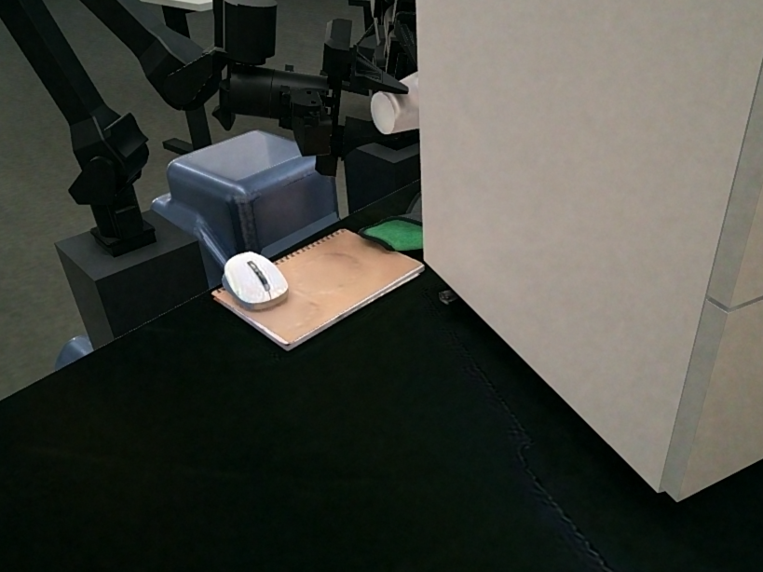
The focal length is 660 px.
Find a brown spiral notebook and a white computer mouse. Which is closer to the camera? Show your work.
Brown spiral notebook: pixel (319, 269), depth ≈ 80.4 cm
White computer mouse: pixel (267, 290), depth ≈ 72.9 cm
Depths: 72.9 < 80.4
Answer: white computer mouse
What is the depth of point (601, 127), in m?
0.43
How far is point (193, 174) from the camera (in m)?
1.03
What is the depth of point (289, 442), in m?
0.58
